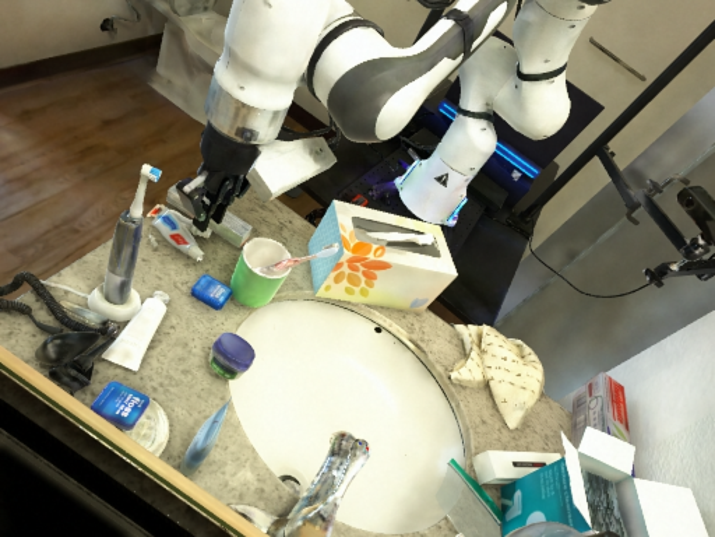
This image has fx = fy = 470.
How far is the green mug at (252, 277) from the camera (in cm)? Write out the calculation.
True size ≈ 10.6 cm
Edge pixels: (238, 300), (277, 242)
Size in the image = √((277 - 238)² + (300 - 242)²) = 70 px
Distance from the camera = focal length × true size / size in the image = 470 × 10.6 / 70 = 71.2 cm
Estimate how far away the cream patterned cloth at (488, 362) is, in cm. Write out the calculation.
True size ≈ 17.4 cm
Edge pixels: (459, 338), (536, 402)
Size in the image = √((536 - 459)² + (402 - 338)²) = 100 px
Distance from the camera = focal length × true size / size in the image = 470 × 17.4 / 100 = 81.8 cm
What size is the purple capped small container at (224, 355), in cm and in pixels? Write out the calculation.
True size ≈ 5.9 cm
Edge pixels: (215, 371), (245, 341)
Size in the image = √((245 - 215)² + (371 - 341)²) = 42 px
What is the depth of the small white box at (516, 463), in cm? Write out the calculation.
True size ≈ 4.2 cm
Edge pixels: (516, 452), (516, 479)
Size in the image = 479 - 452 = 27 px
Distance from the camera = focal length × true size / size in the image = 470 × 4.2 / 27 = 73.1 cm
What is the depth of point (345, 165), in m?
1.19
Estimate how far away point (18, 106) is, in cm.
186.0
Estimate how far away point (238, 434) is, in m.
0.59
